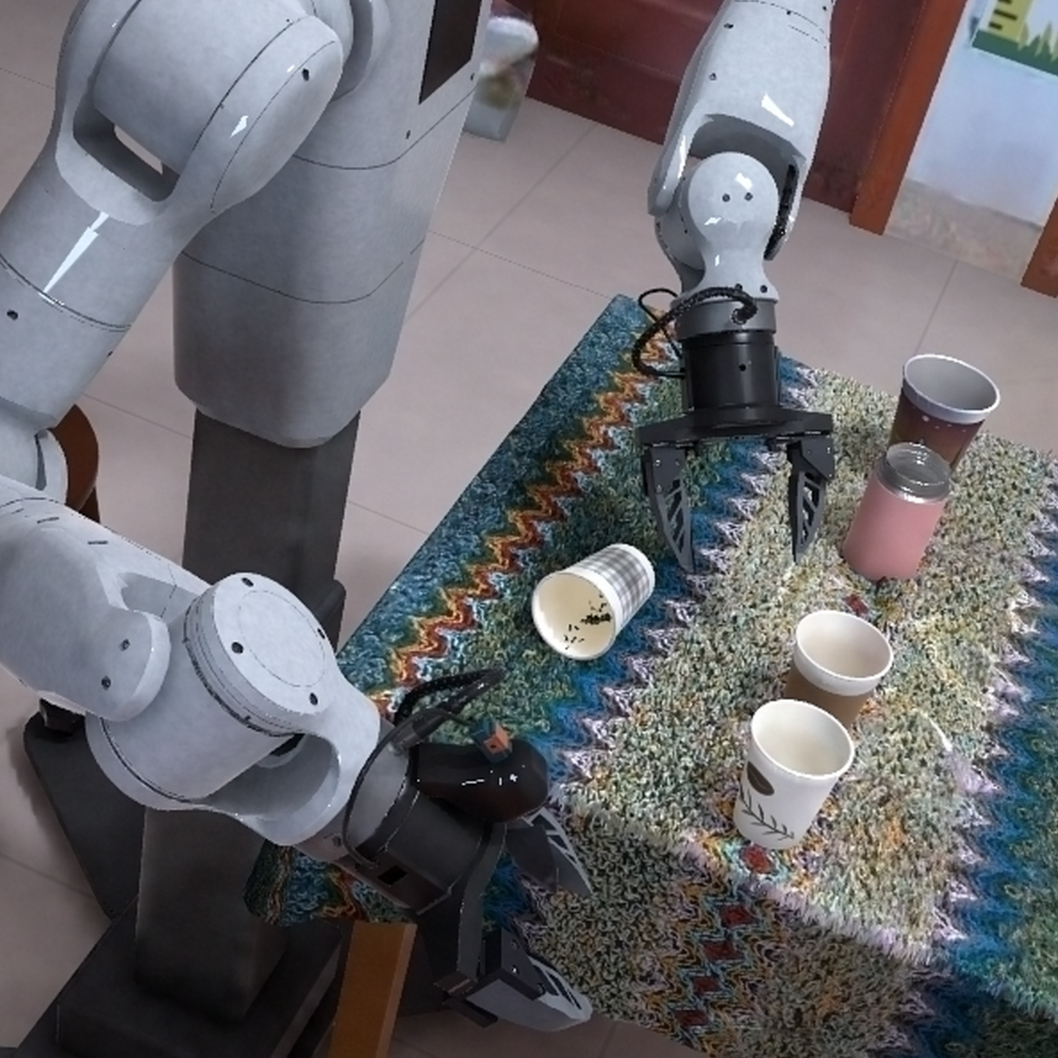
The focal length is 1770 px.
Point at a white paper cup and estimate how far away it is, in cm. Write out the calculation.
Location: (796, 787)
Edge pixels: (780, 849), (809, 704)
Size in the image = √((809 − 780)² + (849 − 704)²) = 148 px
Real size ≈ 10.5 cm
Depth = focal length × real size ÷ size in the image = 1770 × 10.5 ÷ 148 = 125.6 cm
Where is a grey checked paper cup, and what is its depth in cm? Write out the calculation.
Location: (575, 591)
Edge pixels: (538, 632), (654, 576)
Size in the image = √((654 − 538)² + (632 − 576)²) = 129 px
Real size ≈ 10.4 cm
Depth = focal length × real size ÷ size in the image = 1770 × 10.4 ÷ 129 = 142.7 cm
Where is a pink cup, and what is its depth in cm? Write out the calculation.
Location: (892, 502)
Edge pixels: (871, 579), (925, 446)
Size in the image = √((925 − 871)² + (579 − 446)²) = 144 px
Real size ≈ 12.2 cm
Depth = focal length × real size ÷ size in the image = 1770 × 12.2 ÷ 144 = 150.0 cm
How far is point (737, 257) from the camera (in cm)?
128.6
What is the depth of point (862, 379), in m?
3.137
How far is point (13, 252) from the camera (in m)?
0.965
